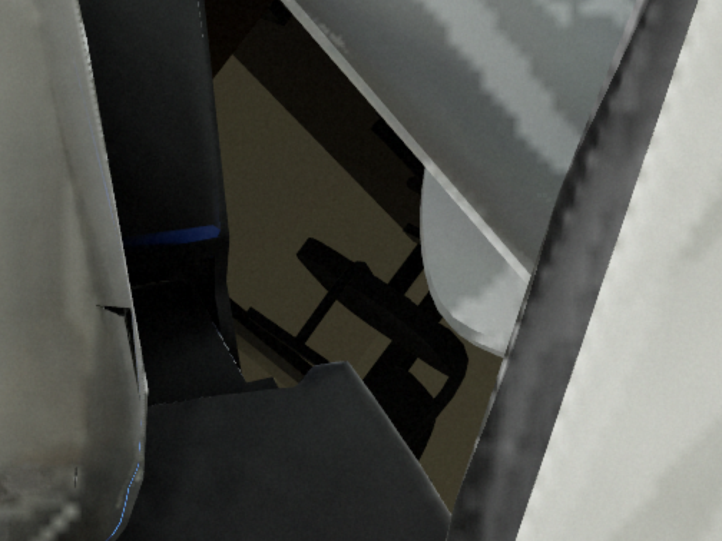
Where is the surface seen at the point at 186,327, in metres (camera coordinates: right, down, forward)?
(-0.016, 0.005, 0.123)

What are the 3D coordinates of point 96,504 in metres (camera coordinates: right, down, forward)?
(-0.012, 0.011, 0.063)

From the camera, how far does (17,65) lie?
0.066 meters

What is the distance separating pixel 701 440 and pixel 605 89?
1.1 cm

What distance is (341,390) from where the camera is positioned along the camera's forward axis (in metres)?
0.113

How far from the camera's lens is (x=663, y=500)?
35mm

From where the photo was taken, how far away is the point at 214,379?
0.118 meters

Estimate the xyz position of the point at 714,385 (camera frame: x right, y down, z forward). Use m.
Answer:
(0.009, 0.003, 0.034)

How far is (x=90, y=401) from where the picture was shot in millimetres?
63

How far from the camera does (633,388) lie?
37mm

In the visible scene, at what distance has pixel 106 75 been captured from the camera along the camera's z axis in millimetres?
112

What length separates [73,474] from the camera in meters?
0.062

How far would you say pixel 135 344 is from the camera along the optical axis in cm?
6.6
